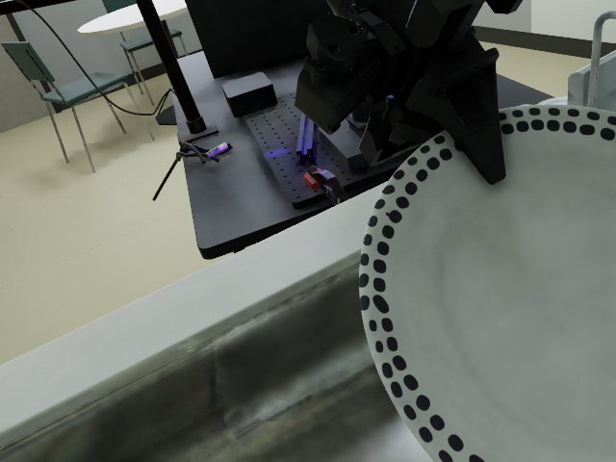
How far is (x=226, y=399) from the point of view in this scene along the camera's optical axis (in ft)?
1.774

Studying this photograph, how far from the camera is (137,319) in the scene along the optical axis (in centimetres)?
54.0

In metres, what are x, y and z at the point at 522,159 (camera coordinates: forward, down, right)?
(0.339, -0.046, 0.137)

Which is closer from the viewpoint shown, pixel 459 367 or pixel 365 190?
pixel 459 367

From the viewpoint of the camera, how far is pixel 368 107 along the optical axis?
0.759m

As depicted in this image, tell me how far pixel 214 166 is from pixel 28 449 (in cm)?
56.3

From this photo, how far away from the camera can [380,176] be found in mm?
747

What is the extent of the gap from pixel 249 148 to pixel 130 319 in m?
0.487

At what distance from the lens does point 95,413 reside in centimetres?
47.9

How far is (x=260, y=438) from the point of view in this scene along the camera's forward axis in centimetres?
55.2

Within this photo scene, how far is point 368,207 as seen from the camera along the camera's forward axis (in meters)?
0.614

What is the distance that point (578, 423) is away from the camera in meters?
0.268

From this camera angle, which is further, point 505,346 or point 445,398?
point 505,346

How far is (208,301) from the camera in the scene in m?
0.536

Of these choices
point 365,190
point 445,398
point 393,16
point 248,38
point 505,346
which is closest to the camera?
point 445,398

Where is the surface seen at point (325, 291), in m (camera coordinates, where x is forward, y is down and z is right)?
(0.543, 0.062, 0.018)

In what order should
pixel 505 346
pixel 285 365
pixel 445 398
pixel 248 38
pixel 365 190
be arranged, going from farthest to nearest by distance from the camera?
pixel 248 38 → pixel 365 190 → pixel 285 365 → pixel 505 346 → pixel 445 398

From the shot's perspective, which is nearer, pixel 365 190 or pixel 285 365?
pixel 285 365

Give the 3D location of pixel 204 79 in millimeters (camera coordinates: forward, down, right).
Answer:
(1430, -410, -280)

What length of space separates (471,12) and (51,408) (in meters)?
0.453

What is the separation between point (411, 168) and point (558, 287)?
4.28 inches

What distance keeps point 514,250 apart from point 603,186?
0.079 m

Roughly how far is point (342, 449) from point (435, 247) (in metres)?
0.301
